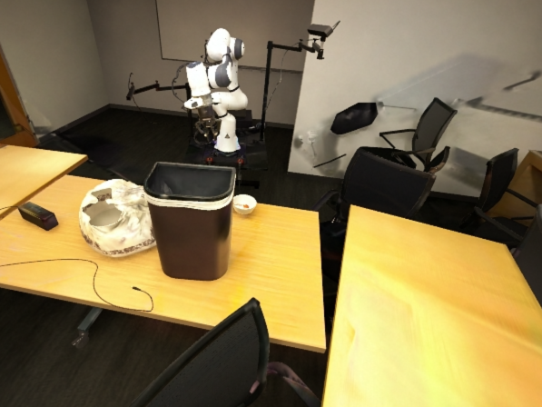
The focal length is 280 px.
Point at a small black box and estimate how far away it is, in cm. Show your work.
Location: (35, 211)
Opposite edges: (18, 206), (57, 225)
Size in the image = sqrt((57 - 18)^2 + (225 - 206)^2) = 43 px
Actual size: about 20.3 cm
Depth = focal length * actual size / size in the image = 280 * 20.3 / 43 = 132.2 cm
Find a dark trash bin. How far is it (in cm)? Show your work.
Location: (208, 240)
Opposite edges: (156, 243), (231, 234)
Size in the image = sqrt((231 - 156)^2 + (243 - 234)^2) = 76 px
Actual size: about 27.7 cm
Depth = focal length * actual size / size in the image = 280 * 27.7 / 76 = 102.1 cm
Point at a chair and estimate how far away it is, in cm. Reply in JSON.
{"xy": [436, 134], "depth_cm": 228.2}
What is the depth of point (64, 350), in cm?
157.0
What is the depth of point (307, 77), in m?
2.668
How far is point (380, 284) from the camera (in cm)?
114.1
